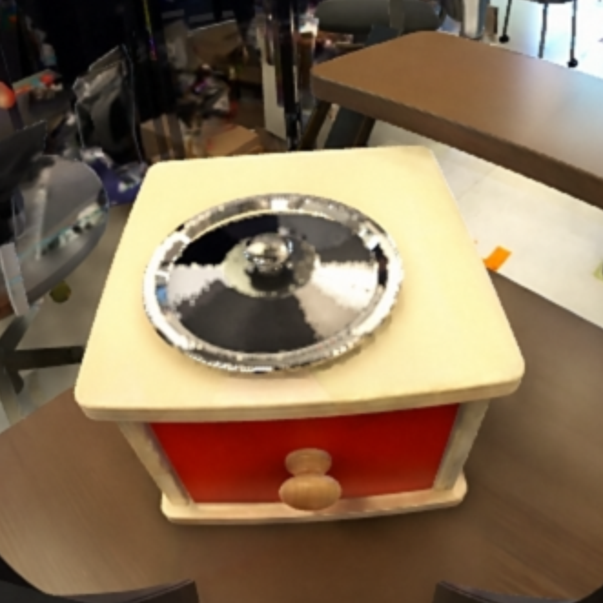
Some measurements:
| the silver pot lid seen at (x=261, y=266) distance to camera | 189 mm |
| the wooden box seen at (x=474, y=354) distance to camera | 163 mm |
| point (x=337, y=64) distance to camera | 309 mm |
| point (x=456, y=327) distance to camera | 172 mm |
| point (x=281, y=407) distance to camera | 157 mm |
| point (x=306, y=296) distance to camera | 181 mm |
